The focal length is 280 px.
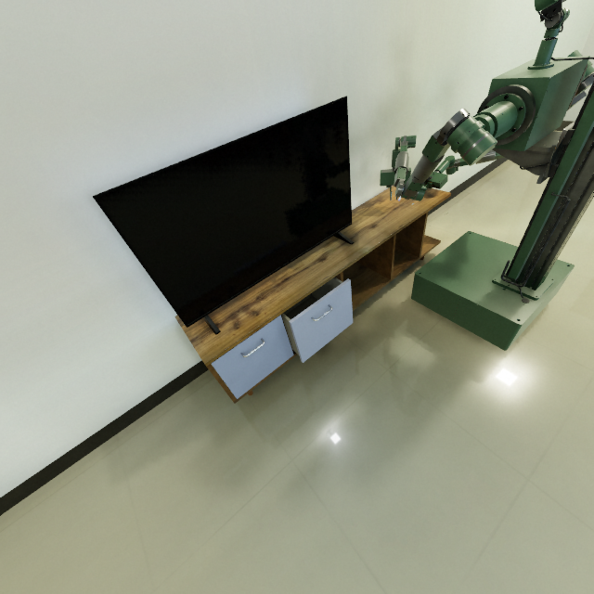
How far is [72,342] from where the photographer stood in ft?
3.446

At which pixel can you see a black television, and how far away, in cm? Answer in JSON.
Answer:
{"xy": [200, 212], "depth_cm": 94.0}

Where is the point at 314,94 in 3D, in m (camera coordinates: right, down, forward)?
(0.073, -0.859, 1.168)

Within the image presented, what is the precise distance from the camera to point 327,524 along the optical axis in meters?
0.991

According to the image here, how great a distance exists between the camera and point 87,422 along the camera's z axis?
4.114 ft

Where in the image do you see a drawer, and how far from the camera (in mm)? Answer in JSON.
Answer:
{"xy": [252, 360], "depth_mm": 1202}

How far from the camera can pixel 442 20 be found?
1397mm

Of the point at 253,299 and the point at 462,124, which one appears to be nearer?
the point at 462,124

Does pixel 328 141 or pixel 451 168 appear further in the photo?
pixel 451 168

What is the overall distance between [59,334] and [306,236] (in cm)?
105.2

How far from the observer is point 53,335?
3.278 feet

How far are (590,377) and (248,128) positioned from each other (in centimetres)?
176.2

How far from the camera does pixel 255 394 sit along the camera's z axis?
1.401 meters

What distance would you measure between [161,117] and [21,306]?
30.25 inches

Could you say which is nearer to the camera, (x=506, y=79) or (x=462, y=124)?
(x=462, y=124)

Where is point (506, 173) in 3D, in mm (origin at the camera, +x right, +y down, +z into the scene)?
(1915, -1134, 2523)

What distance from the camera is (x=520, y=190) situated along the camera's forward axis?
7.482 feet

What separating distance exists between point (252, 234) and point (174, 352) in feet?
2.366

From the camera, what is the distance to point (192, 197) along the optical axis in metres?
0.902
